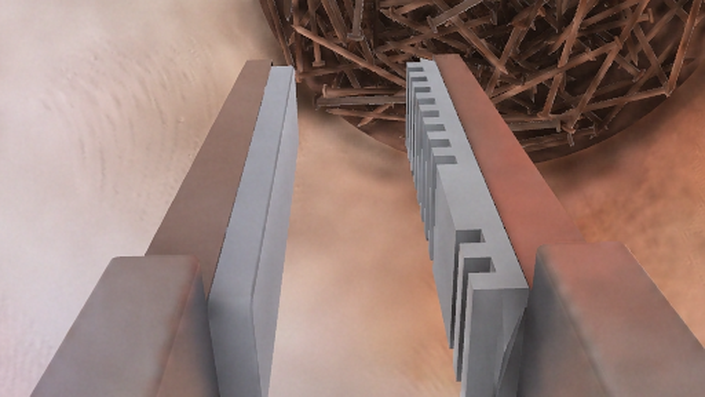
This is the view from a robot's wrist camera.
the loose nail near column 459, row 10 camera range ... 9.9 in
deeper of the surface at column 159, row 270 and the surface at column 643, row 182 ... the surface at column 643, row 182
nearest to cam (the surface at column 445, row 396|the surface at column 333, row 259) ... the surface at column 445, row 396
